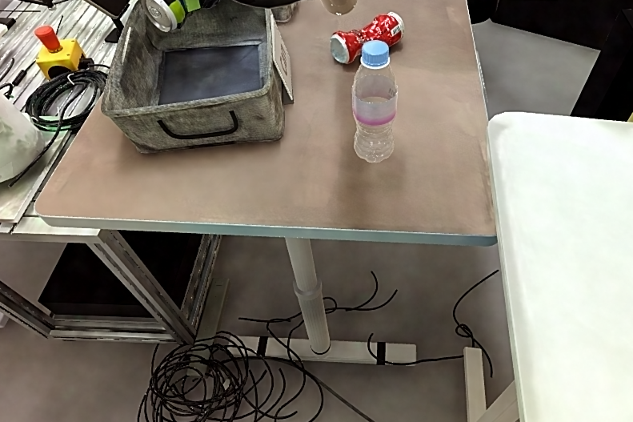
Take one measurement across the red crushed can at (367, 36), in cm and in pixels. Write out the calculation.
Physical size ≈ 13.3 cm
Edges: (331, 51), (403, 23)
Size in the image = √((403 - 331)² + (51 - 23)²) = 77 px
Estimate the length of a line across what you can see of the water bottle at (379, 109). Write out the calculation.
Physical size ≈ 5.5 cm
Edges: (352, 109), (396, 109)
Size in the image = 396 - 352 = 44 px
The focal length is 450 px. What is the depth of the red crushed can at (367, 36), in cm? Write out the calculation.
Distance from the camera = focal length × physical size / size in the image = 450 × 13.3 / 77 = 77.7 cm
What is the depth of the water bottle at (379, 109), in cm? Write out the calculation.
Distance from the camera = focal length × physical size / size in the image = 450 × 5.5 / 44 = 56.2 cm
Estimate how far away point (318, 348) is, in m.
1.205
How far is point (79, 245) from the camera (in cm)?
127.3
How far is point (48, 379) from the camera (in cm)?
127.1
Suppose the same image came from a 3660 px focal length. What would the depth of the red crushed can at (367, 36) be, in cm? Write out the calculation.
Distance from the camera = focal length × physical size / size in the image = 3660 × 13.3 / 77 = 632.2 cm
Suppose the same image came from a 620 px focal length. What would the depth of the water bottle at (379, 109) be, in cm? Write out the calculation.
Distance from the camera = focal length × physical size / size in the image = 620 × 5.5 / 44 = 77.5 cm
